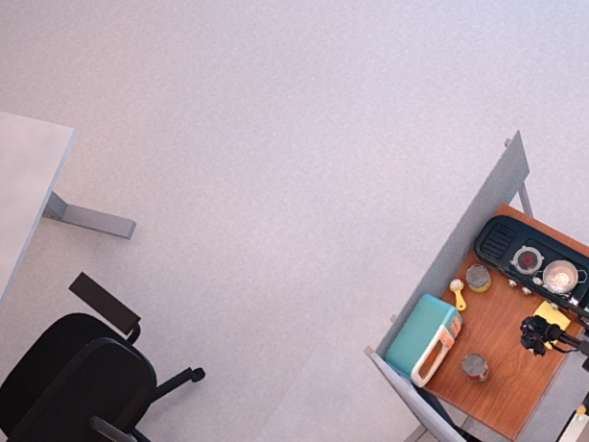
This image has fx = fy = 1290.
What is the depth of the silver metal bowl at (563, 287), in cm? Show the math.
True span ≈ 9.5 cm
Edge pixels: (549, 289), (571, 263)
Span in the image = sqrt((571 - 549)^2 + (289 - 263)^2) = 34 px
Distance = focal length * true span / span in the image = 1290 * 9.5 / 34 = 360.4 cm
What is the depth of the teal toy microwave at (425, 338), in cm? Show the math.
True span ≈ 24.1 cm
Edge pixels: (402, 376), (447, 303)
Span in the image = sqrt((447 - 402)^2 + (376 - 303)^2) = 86 px
Distance = focal length * true span / span in the image = 1290 * 24.1 / 86 = 361.5 cm
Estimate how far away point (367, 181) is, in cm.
475.7
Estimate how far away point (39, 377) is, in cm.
422.2
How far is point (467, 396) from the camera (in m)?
3.627
